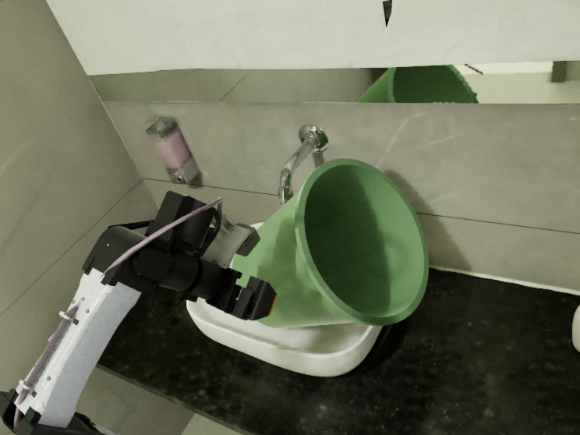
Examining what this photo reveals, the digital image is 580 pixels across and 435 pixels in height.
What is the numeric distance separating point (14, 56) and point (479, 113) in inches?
40.68

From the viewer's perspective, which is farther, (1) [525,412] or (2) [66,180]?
(2) [66,180]

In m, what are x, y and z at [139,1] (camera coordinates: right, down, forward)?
(-0.320, -0.460, 1.087)

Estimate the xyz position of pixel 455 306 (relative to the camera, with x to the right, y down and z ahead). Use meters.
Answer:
(0.351, 0.190, 1.115)

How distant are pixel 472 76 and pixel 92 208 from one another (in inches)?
41.11

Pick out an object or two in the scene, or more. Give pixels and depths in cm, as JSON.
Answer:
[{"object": "chrome wall tap", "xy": [310, 134], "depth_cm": 110.8}, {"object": "wall mirror", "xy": [173, 88], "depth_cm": 122.6}, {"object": "wall soap dispenser", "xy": [175, 155], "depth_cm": 132.5}]

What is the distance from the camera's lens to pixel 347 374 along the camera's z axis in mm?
1053

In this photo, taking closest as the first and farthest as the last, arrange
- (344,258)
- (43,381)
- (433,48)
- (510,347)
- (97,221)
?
(43,381), (433,48), (510,347), (344,258), (97,221)

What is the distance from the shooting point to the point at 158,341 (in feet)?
4.122

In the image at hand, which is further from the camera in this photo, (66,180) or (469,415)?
(66,180)

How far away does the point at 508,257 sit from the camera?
42.97 inches

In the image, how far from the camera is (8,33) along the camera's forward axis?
1168 millimetres

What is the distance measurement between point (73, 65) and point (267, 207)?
24.69 inches

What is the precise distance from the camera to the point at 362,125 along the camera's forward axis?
1043mm

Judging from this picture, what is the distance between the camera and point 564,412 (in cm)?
89.5

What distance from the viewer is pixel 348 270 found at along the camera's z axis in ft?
3.715

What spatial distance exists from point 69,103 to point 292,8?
70.7 centimetres

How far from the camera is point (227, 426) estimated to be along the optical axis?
3.471ft
